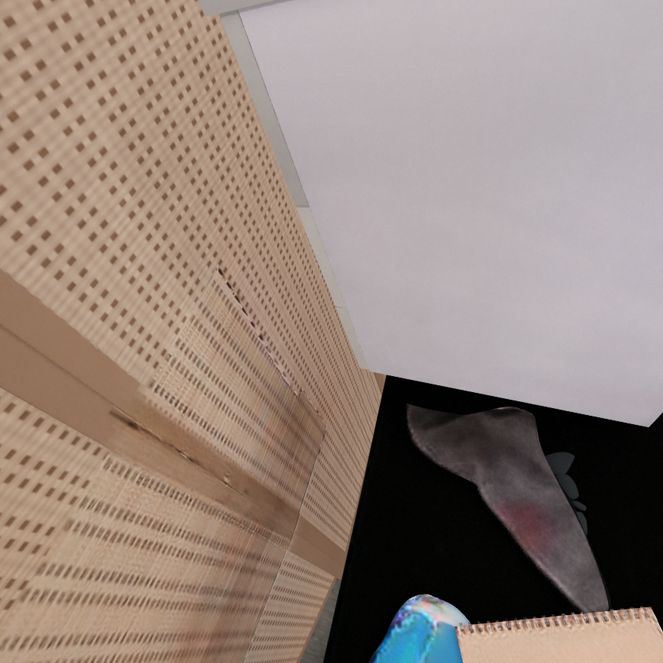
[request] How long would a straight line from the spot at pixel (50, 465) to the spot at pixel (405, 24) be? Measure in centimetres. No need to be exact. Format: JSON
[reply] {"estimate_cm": 45}
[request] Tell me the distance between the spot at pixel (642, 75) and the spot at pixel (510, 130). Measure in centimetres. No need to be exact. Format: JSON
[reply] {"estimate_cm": 7}
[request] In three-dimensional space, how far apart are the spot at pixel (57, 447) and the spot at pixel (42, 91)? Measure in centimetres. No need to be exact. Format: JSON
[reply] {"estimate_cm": 30}
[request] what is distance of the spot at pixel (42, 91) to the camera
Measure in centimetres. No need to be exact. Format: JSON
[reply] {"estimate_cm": 30}
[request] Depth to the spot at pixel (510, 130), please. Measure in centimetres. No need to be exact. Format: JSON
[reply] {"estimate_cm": 27}
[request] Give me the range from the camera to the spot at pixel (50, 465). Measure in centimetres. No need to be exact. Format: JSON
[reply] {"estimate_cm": 36}
